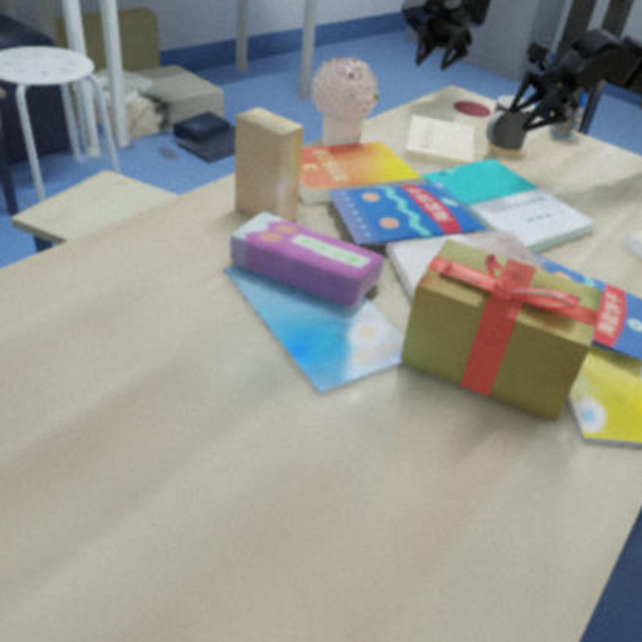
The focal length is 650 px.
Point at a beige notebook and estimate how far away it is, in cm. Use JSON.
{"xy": [459, 141], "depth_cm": 137.7}
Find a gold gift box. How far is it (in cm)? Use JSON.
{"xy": [449, 334], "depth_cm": 77.4}
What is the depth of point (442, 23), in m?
1.407
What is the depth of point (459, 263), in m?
0.804
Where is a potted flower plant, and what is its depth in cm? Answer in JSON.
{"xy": [348, 102], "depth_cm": 118.8}
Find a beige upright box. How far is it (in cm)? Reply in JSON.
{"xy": [267, 155], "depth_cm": 96.6}
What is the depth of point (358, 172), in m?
1.171
